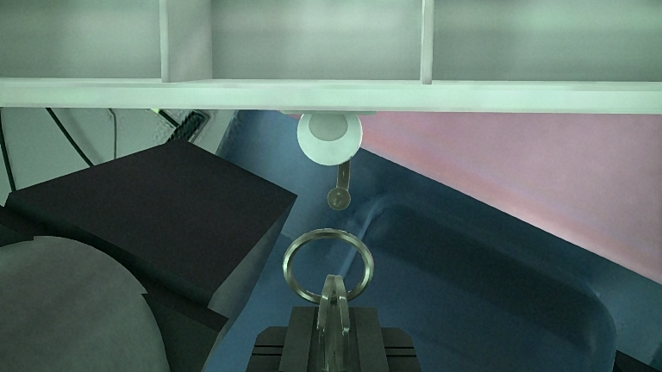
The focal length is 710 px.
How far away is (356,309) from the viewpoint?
155 mm

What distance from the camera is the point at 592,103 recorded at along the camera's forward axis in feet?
0.474

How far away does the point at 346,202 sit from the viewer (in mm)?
161

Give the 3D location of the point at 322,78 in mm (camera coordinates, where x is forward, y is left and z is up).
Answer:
(188, 2, 29)

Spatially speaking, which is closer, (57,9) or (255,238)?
(57,9)

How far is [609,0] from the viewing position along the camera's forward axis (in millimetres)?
178

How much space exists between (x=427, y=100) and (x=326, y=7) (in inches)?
2.07

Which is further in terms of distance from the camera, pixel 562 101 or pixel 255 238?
pixel 255 238

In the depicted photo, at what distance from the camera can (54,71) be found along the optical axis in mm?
197

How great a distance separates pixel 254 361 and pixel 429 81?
0.069m

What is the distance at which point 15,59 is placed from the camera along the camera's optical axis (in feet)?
0.650

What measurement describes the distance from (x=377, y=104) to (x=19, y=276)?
11.40 inches

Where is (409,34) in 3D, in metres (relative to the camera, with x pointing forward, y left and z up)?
(0.185, -0.020, 0.040)

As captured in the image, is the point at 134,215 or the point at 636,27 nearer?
the point at 636,27

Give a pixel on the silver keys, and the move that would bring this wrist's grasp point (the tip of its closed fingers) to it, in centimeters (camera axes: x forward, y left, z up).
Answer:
(335, 322), offset (-0.2, 0.0, 0.9)

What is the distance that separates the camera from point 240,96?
15.2cm

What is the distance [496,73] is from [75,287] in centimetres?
27.9

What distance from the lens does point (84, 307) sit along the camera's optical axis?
1.221ft
